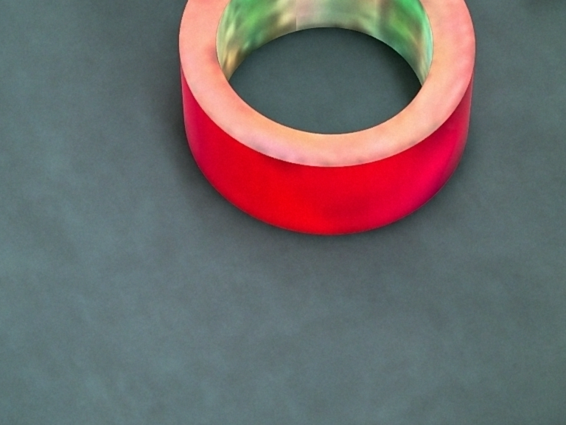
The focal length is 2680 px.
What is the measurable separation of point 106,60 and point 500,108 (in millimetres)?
143

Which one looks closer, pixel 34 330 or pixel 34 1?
pixel 34 330

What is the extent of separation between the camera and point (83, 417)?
35.14 inches

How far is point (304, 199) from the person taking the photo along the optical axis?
911 millimetres

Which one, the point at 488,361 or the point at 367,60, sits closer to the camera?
the point at 488,361

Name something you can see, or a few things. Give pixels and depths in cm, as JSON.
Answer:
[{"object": "red tape roll", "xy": [302, 181], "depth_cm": 90.1}]

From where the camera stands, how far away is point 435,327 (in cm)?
91.2

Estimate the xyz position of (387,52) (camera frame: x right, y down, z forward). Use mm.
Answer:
(38, -58, 970)

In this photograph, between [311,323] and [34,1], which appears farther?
[34,1]

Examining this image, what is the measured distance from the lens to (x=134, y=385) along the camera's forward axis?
89.9 cm

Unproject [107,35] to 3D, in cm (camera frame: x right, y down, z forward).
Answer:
(-6.3, -6.4, 97.2)

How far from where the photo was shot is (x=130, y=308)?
0.914 meters

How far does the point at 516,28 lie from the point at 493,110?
3.7 centimetres

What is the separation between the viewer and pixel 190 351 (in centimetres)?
90.6

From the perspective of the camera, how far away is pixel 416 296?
918mm

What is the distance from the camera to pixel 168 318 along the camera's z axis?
2.993 feet

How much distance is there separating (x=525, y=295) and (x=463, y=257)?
2.5 cm

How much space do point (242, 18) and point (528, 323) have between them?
148 millimetres
